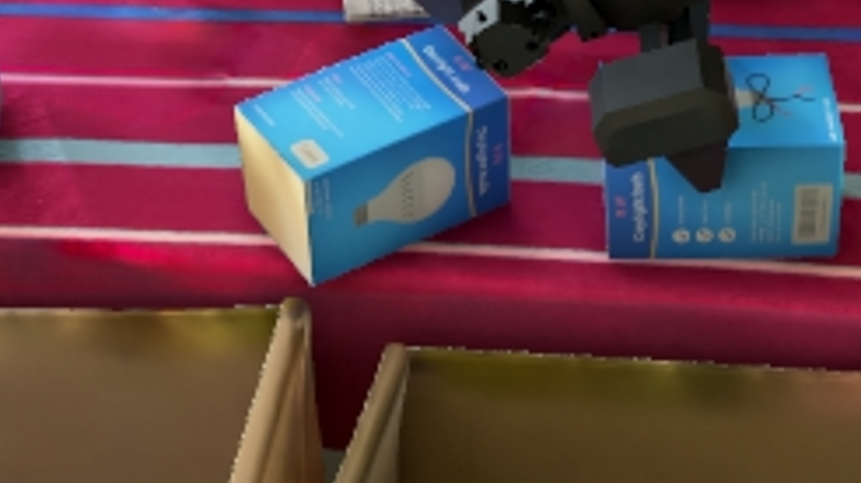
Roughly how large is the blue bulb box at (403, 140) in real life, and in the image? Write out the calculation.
Real size ≈ 14.3 cm
Edge pixels: (248, 207), (506, 96)
Apparent size = √((506 - 248)² + (207 - 96)²) = 281 px
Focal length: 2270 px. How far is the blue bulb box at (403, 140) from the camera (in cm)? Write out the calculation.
Depth = focal length · real size / apparent size = 2270 · 14.3 / 281 = 115.5 cm
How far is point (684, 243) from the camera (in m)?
1.095
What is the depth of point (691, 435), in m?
1.115
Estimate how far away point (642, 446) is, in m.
1.125
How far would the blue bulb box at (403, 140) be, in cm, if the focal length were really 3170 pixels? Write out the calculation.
Depth = focal length · real size / apparent size = 3170 · 14.3 / 281 = 161.3 cm
